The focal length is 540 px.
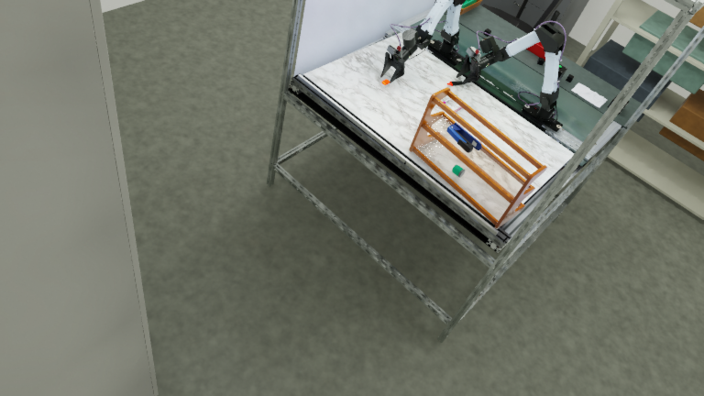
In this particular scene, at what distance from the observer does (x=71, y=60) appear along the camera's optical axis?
2.962ft

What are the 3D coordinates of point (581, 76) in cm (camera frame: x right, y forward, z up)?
(126.5, 296.1, 66.9)

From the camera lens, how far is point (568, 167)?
169.3 cm

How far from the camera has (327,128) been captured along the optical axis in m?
2.42

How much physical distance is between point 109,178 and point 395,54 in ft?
5.25

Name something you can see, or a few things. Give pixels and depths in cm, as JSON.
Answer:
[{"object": "shelf", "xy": [485, 169], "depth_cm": 205.1}, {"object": "rag", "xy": [588, 94], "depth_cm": 284.3}, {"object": "blue stapler", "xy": [459, 133], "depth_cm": 211.7}]

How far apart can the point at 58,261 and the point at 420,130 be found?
1405mm

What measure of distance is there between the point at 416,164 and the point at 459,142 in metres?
0.22

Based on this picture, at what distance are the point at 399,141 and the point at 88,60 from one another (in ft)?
4.96

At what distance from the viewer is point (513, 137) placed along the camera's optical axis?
2485 mm

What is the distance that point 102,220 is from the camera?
4.016 ft

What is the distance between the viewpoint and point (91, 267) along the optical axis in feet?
4.27

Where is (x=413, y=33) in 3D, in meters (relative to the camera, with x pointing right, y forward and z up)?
(0.278, 2.418, 0.740)

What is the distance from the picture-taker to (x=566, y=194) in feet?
8.13

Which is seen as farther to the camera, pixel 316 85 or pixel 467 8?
pixel 467 8

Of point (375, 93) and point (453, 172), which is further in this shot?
point (375, 93)

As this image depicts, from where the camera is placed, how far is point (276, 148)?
2789 millimetres

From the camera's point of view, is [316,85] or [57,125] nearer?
[57,125]
